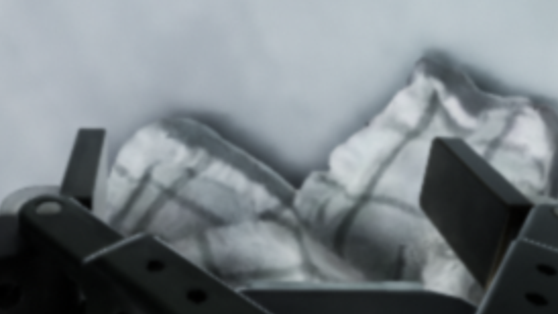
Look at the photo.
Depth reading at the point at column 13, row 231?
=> 108 millimeters.
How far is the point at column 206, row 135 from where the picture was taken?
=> 223 millimeters.
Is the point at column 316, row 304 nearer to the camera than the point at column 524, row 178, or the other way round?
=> The point at column 316, row 304.
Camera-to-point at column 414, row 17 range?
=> 227 millimeters.
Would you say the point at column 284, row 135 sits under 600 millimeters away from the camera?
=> Yes.
